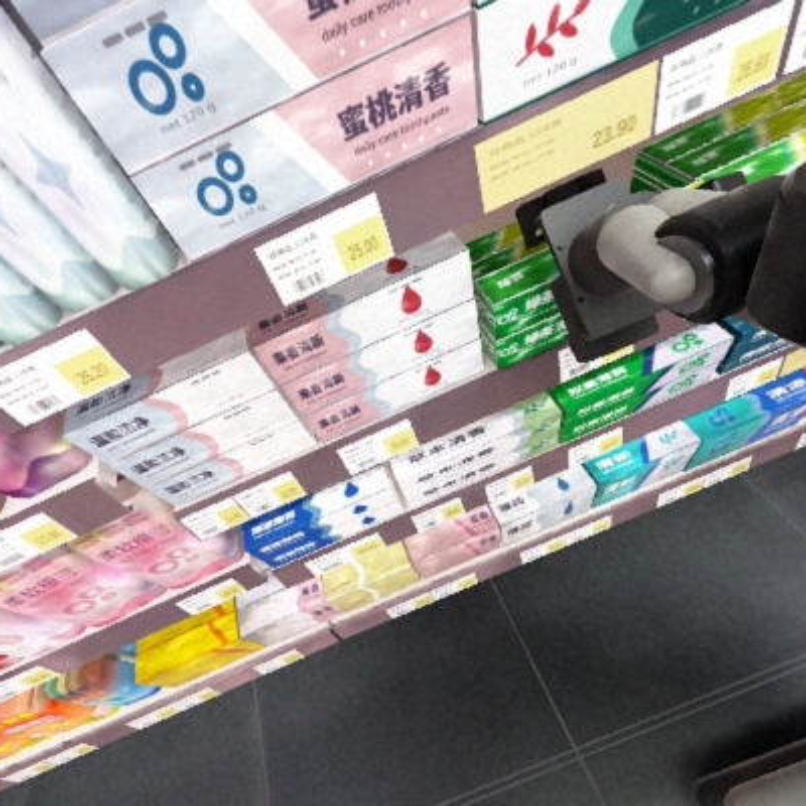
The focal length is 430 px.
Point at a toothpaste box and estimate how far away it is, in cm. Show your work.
Location: (337, 131)
Edge pixels: (161, 221), (473, 71)
Span in the image = √((473 - 161)² + (221 - 71)²) = 346 px
Real span ≈ 19.7 cm
Distance from the camera = focal length × real span / span in the image = 430 × 19.7 / 346 = 24.5 cm
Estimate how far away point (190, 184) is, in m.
0.241
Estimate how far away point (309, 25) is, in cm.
20.6
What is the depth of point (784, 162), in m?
0.376
